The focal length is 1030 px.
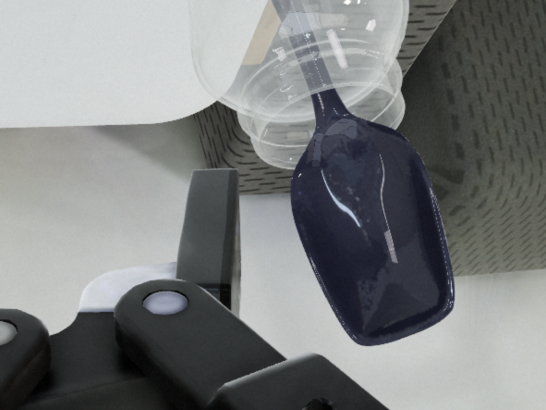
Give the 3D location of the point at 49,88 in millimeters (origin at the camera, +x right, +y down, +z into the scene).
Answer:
(-132, -69, 608)

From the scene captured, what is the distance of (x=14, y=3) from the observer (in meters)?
0.54

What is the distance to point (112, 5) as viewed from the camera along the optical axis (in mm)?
556

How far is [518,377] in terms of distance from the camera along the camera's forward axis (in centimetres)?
90.2

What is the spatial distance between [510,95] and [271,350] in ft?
2.40

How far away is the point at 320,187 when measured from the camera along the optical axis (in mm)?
402

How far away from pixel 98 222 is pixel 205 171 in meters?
0.71

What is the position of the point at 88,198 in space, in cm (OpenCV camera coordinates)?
(-15.4, -0.6, 86.3)

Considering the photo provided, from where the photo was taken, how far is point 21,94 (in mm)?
607

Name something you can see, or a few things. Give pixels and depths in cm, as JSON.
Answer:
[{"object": "dark spoon", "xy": [372, 173], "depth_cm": 39.9}]

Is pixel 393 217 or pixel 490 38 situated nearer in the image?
pixel 393 217

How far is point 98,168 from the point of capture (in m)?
0.88

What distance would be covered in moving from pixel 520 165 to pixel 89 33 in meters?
0.37

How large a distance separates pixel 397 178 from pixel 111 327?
28.0 centimetres

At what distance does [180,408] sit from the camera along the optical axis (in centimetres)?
10.6

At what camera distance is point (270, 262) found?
2.904ft

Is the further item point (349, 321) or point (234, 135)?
point (234, 135)

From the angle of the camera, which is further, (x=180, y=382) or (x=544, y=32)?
(x=544, y=32)
